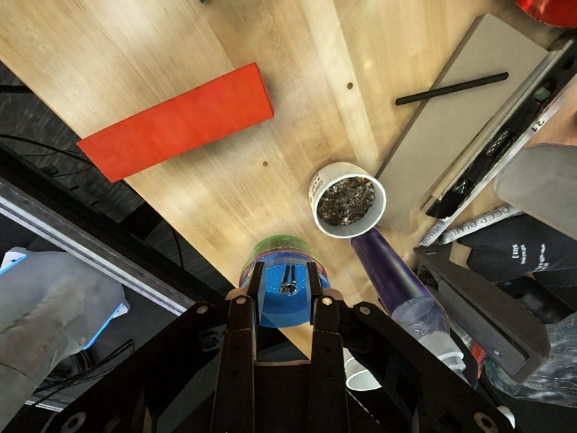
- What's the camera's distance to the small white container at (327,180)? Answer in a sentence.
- By my estimate, the small white container at (327,180) is 214 mm from the camera.
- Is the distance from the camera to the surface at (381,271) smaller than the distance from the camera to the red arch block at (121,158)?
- no
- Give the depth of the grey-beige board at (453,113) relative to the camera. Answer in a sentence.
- The camera's distance to the grey-beige board at (453,113) comes out to 221 mm.
